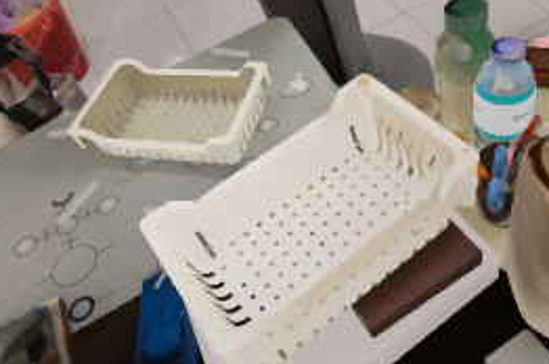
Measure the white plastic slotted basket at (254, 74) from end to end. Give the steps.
Physical size: about 30.2 cm
Endpoints: (84, 108), (259, 113)
Apparent size = sqrt((259 - 84)^2 + (113 - 108)^2) = 175 px
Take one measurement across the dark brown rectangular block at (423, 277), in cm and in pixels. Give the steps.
Physical size: about 15.3 cm
Endpoints: (366, 328), (469, 237)
Apparent size = sqrt((469 - 366)^2 + (328 - 237)^2) = 137 px
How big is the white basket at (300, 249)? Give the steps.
Physical size: about 29.7 cm
Endpoints: (184, 299), (420, 112)
Apparent size = sqrt((420 - 184)^2 + (299 - 112)^2) = 301 px
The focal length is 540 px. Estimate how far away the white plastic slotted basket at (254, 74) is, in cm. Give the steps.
Distance = focal length * physical size / apparent size = 540 * 30.2 / 175 = 93.2 cm
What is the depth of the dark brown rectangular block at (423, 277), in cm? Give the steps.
Distance = focal length * physical size / apparent size = 540 * 15.3 / 137 = 60.3 cm
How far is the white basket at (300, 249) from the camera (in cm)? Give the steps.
Distance = focal length * physical size / apparent size = 540 * 29.7 / 301 = 53.3 cm
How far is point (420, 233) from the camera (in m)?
0.55
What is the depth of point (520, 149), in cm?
60.0
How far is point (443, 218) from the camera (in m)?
0.55
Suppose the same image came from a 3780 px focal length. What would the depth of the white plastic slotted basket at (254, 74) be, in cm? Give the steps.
Distance = focal length * physical size / apparent size = 3780 * 30.2 / 175 = 652.3 cm
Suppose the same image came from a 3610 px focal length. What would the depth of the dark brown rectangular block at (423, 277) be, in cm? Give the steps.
Distance = focal length * physical size / apparent size = 3610 * 15.3 / 137 = 403.2 cm
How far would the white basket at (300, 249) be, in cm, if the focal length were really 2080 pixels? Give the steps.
Distance = focal length * physical size / apparent size = 2080 * 29.7 / 301 = 205.2 cm
